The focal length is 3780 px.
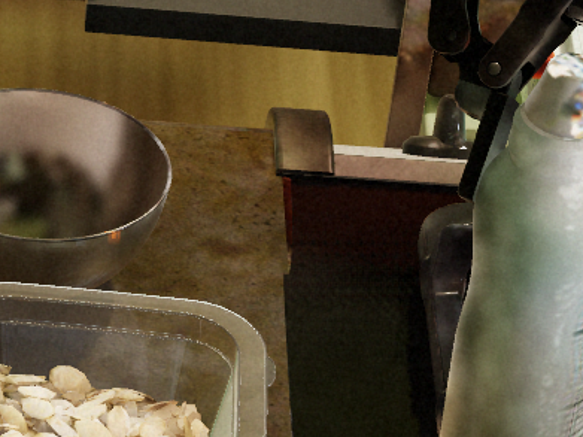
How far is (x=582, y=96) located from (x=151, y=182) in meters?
0.51

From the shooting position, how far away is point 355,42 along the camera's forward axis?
7.024 ft

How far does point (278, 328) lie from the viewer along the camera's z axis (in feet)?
5.64

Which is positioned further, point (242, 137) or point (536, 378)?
point (242, 137)

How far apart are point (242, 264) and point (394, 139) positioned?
316mm

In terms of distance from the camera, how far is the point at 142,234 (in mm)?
1684

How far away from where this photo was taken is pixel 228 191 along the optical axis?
180.5 cm

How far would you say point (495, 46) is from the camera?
1284 mm

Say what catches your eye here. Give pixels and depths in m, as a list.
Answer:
- white spray bottle [510,334]: 1.288 m
- small metal bowl [30,169]: 1.761 m

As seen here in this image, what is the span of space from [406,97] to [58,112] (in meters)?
0.33

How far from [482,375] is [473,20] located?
0.403 ft

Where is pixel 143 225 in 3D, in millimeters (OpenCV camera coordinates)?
(-66, 3, 1680)

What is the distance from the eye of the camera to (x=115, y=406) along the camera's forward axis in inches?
62.87

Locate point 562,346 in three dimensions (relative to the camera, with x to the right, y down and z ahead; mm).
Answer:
(93, 44, 1290)

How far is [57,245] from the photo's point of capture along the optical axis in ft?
5.43

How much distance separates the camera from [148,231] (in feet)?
5.55
